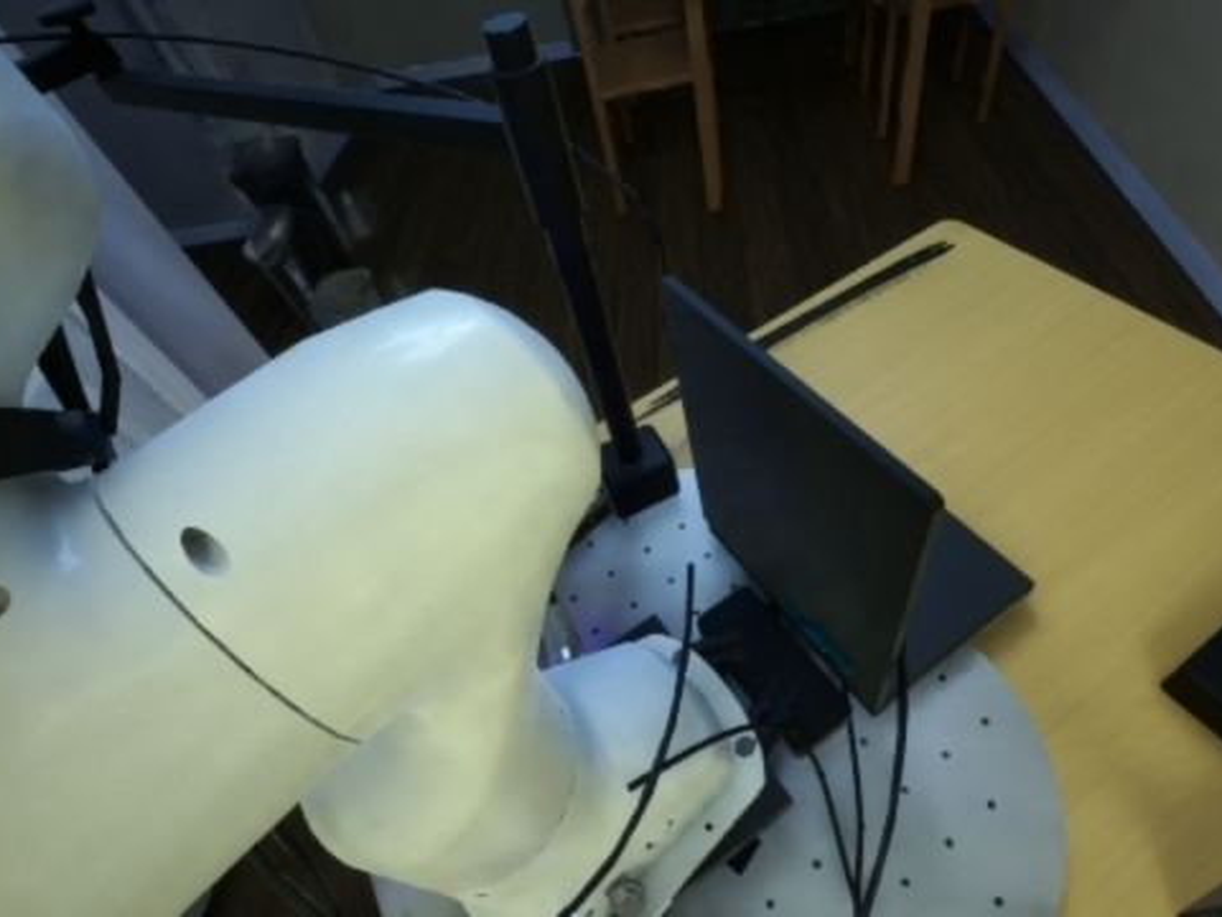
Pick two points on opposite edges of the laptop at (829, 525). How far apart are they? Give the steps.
Physical size ≈ 30.3 cm
Endpoints: (674, 370), (957, 653)
Apparent size = √((957 − 674)² + (653 − 370)²) = 400 px
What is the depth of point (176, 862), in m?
0.163
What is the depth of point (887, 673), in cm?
42.9
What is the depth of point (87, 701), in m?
0.146
